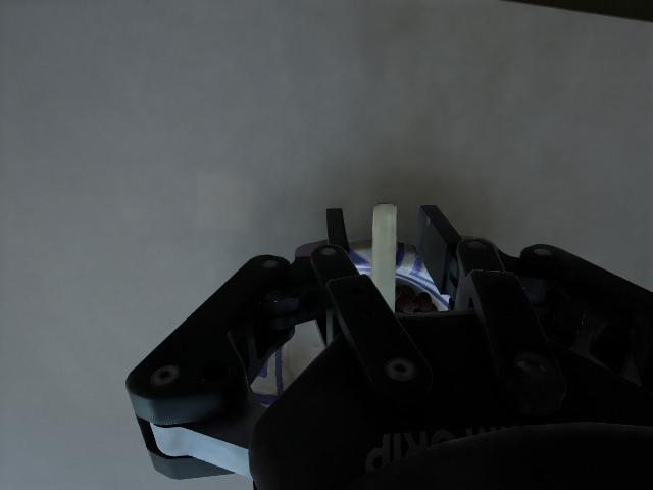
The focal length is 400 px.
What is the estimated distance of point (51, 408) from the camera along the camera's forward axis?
0.250m

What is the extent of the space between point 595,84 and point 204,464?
0.248 m

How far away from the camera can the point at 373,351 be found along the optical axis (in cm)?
8.0

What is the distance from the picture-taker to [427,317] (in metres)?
0.102

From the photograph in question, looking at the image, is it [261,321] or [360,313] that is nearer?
[360,313]

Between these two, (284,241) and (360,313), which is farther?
(284,241)

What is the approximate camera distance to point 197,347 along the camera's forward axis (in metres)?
0.089

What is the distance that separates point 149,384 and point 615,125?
25.4 cm

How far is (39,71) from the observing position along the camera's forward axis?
201 mm

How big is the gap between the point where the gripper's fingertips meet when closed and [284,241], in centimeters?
7.1

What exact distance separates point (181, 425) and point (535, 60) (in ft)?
0.751

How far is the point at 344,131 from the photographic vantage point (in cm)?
21.2

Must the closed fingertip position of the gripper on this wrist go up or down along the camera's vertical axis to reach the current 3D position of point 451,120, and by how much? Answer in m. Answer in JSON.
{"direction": "up", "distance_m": 0.059}

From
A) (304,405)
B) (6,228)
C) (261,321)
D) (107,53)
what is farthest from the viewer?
(6,228)

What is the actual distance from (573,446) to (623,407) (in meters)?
0.047

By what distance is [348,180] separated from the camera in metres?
0.219

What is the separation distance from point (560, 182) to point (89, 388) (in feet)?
1.008

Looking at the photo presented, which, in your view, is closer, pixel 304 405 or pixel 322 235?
pixel 304 405

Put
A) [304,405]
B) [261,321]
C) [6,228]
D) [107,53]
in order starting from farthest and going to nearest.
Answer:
[6,228] → [107,53] → [261,321] → [304,405]

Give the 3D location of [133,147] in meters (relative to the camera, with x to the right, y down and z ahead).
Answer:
(-0.103, -0.052, 0.212)

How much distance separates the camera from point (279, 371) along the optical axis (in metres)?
0.235

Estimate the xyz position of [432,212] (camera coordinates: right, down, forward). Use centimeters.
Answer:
(4.3, -1.3, 16.0)

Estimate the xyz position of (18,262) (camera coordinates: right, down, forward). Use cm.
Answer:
(-17.5, 1.0, 22.6)

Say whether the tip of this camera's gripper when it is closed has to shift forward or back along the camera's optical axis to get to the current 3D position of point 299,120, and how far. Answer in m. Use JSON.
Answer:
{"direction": "forward", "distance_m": 0.037}

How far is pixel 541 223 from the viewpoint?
8.99 inches

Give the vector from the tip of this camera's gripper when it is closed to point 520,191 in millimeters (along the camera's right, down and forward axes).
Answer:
(87, -23, 49)

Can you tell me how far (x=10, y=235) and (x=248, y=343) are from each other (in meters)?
0.196
